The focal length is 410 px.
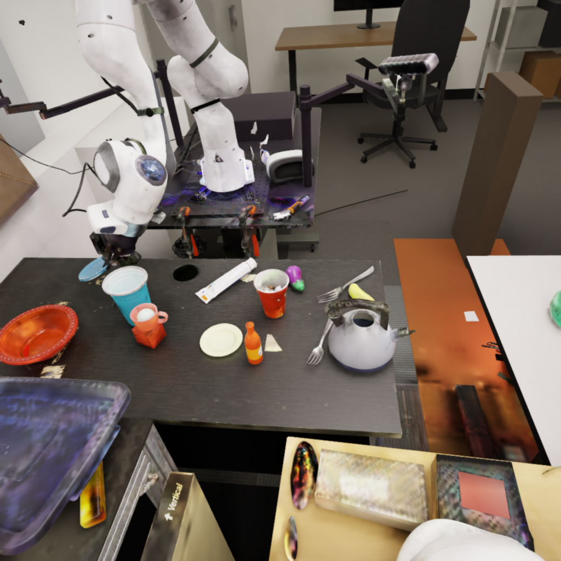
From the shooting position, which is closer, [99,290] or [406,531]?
[406,531]

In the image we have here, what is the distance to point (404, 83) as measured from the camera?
3.161 feet

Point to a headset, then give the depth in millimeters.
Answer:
(277, 172), 1419 millimeters

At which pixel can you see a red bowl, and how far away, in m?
(18, 337), 0.949 m

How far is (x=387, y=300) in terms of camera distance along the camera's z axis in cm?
204.0

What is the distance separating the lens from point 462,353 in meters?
1.77

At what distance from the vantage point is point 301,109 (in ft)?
4.04

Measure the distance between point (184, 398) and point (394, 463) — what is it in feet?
1.37

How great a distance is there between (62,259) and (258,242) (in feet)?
2.19

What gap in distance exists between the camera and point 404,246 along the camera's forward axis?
2.36 metres

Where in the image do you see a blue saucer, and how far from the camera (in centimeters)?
(91, 268), 110.3 centimeters

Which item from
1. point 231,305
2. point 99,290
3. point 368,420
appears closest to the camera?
point 368,420

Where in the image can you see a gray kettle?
(369, 347)

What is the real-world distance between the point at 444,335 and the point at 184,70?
1.49 metres

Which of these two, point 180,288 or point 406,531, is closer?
point 406,531

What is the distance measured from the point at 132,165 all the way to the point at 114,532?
0.64 meters

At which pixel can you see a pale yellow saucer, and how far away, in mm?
[219,344], 917 mm

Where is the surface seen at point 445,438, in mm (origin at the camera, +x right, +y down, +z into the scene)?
(602, 574, 1488)

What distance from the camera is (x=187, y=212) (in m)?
1.30

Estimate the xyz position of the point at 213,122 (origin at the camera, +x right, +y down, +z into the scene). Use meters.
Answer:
(-0.197, -0.464, 1.198)

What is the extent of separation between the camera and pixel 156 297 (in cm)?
105.4

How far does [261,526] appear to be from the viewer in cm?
130.9
